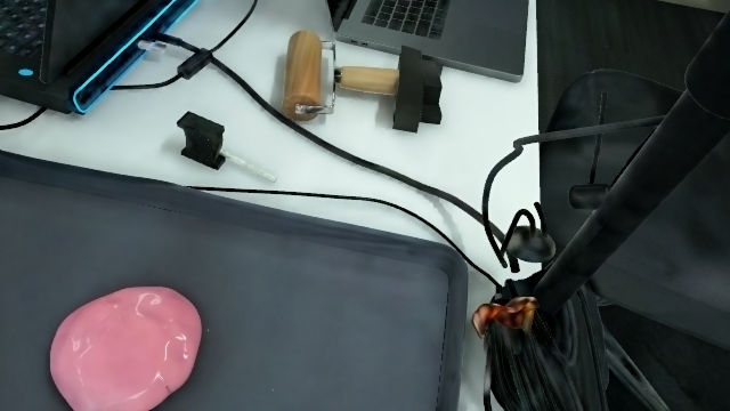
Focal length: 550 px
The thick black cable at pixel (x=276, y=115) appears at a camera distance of 24.0 in.
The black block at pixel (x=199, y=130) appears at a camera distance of 20.8 in.
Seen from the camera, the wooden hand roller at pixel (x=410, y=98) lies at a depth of 23.8 in.
